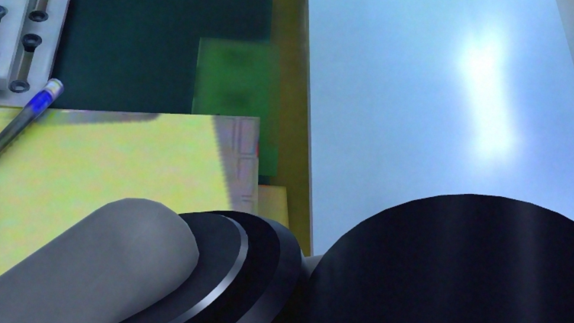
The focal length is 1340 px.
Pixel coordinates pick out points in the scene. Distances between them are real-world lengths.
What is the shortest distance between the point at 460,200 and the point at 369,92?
1796 mm

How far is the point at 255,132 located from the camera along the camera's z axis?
1.924 ft

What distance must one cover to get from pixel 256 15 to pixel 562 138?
1.36m

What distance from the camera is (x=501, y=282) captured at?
0.20 m

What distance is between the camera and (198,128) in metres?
0.59

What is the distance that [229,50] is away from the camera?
2.180 feet

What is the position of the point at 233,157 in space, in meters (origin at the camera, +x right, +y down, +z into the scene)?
(-0.023, -0.002, 0.572)

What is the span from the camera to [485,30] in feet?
7.20

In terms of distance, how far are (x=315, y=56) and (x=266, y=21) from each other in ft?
4.55

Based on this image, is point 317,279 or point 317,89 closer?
point 317,279

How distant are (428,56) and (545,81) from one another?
186 mm

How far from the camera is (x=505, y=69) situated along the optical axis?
6.927ft

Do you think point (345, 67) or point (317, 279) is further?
point (345, 67)

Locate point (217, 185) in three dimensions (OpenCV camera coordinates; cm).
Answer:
(-2.9, 1.0, 55.7)

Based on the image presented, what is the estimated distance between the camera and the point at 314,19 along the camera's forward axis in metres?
2.15

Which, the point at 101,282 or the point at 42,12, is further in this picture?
the point at 42,12

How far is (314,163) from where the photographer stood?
1864 mm

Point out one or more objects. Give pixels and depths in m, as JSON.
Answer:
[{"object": "grey pencil", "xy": [26, 118], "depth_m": 0.577}]
